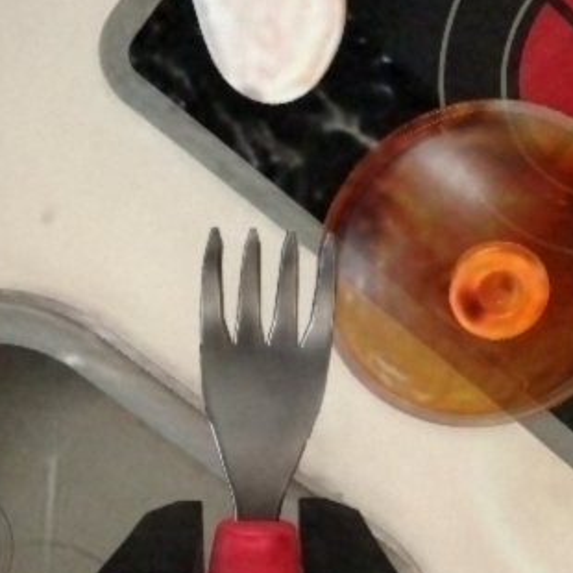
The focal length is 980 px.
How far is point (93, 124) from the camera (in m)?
0.242
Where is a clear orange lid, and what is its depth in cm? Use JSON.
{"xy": [533, 289], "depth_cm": 23.0}
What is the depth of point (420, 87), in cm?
23.6
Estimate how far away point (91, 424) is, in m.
0.334
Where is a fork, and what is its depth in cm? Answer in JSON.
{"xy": [276, 429], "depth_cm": 18.6}
